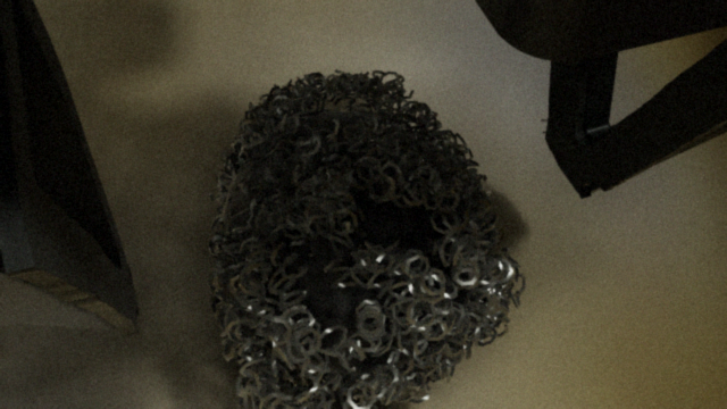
which of the spot at pixel 58,285 and the spot at pixel 591,180 does the camera see from farther away the spot at pixel 591,180
Is the spot at pixel 82,213 or is the spot at pixel 391,125 the farther one from the camera? the spot at pixel 391,125
how far away is the spot at pixel 391,125 from the spot at pixel 494,305 approx. 4.0 centimeters
Along the viewing direction, how far away is the spot at pixel 218,255? approx. 12.2 centimeters
Could you estimate how far the spot at pixel 494,305 is from the camera? approx. 12.1 centimeters
Work out how far the spot at pixel 58,285 is from the spot at pixel 591,180. approx. 10.2 centimeters
Say how far the spot at pixel 82,213 is from the spot at pixel 218,255. approx. 2.3 centimeters
